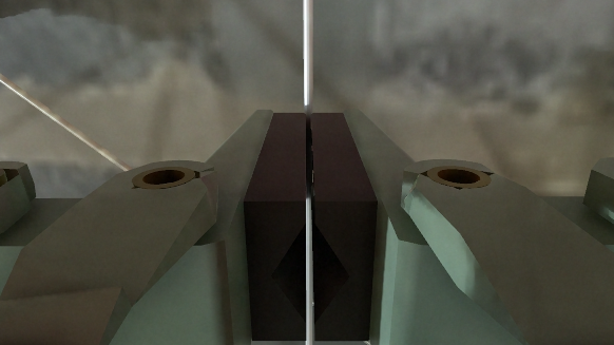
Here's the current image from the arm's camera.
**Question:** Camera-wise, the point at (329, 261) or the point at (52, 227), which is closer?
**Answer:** point at (52, 227)

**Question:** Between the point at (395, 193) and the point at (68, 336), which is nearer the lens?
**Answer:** point at (68, 336)

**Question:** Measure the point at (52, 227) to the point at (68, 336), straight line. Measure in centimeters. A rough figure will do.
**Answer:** 1

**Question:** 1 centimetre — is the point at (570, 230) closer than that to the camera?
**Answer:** No.

